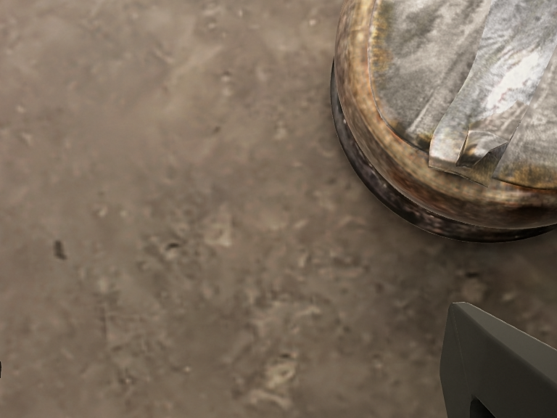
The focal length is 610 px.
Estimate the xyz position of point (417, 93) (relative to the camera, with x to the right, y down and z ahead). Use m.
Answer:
(0.057, -0.047, 0.248)

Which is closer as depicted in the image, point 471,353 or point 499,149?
point 471,353

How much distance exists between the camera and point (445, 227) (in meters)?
0.321

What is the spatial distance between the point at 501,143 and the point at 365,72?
6.2 cm

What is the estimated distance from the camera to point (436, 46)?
9.78 inches

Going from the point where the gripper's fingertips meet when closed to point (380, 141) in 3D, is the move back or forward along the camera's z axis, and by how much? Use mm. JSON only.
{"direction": "forward", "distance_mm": 160}

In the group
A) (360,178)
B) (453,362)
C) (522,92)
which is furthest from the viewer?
(360,178)

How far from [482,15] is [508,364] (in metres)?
0.209

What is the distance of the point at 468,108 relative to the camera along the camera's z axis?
240mm

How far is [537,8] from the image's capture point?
0.793ft

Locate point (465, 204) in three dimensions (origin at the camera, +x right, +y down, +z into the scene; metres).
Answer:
(0.077, -0.002, 0.251)

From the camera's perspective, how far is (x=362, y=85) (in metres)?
0.256

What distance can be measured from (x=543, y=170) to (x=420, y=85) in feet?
0.195

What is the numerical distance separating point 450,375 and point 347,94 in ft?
0.616

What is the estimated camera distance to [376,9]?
25.4 centimetres

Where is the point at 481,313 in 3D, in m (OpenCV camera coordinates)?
(0.028, 0.015, 0.085)

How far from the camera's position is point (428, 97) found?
248mm

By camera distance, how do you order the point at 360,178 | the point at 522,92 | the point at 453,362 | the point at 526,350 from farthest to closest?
1. the point at 360,178
2. the point at 522,92
3. the point at 453,362
4. the point at 526,350

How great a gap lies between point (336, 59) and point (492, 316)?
20.5 centimetres

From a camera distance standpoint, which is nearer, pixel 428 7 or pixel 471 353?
pixel 471 353

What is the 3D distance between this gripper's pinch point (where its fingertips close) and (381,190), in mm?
243

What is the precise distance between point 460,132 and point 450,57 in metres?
0.032

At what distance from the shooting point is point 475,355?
8.0 centimetres

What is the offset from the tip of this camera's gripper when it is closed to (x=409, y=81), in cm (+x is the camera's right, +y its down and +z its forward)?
(6.3, -7.2, 15.4)

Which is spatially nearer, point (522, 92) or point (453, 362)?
point (453, 362)

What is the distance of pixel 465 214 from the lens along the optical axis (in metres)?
0.257
